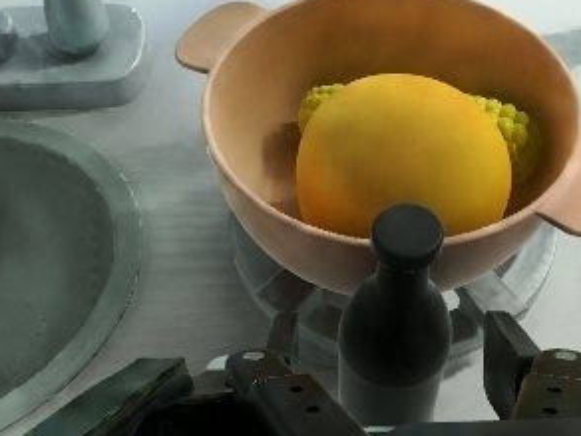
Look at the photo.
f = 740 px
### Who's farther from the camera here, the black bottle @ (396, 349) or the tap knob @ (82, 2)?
tap knob

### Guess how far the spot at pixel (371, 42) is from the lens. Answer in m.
0.285

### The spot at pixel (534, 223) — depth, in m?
0.212

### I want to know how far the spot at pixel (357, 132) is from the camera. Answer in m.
0.210

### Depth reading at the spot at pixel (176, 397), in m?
0.141

